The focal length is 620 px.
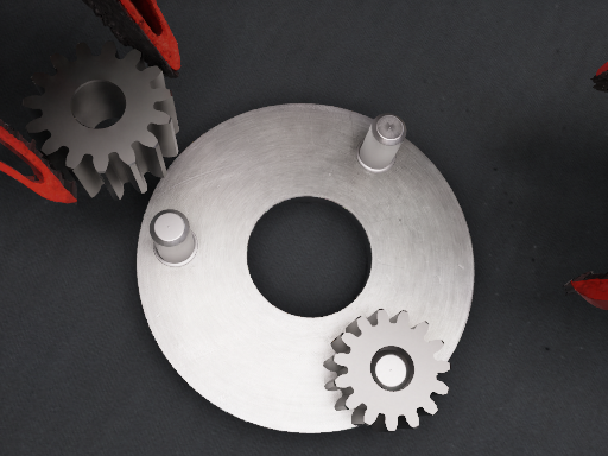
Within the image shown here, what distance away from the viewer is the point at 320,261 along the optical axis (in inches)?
10.22

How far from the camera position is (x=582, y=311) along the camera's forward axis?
0.265 metres

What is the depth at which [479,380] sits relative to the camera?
252mm

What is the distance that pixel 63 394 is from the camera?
234mm

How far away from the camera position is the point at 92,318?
0.243 m

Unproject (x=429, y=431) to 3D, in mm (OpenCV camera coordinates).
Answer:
(49, 80, 244)

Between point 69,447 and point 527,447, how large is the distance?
176 millimetres

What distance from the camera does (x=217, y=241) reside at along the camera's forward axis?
249 mm

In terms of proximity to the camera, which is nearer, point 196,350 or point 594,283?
point 594,283

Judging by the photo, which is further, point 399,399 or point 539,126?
point 539,126

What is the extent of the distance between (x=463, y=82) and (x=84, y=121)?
17.8cm

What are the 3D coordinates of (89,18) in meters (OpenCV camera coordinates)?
(-0.098, -0.095, 0.283)

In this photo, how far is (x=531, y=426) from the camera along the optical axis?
0.248 meters

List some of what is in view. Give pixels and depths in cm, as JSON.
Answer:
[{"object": "silver gear", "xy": [141, 138], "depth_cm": 17.9}, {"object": "silver carrier plate", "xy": [211, 334], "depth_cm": 23.8}]

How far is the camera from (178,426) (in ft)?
0.771

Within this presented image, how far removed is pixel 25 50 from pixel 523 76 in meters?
0.229

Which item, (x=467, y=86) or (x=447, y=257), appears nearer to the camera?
(x=447, y=257)

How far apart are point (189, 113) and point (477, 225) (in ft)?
0.446
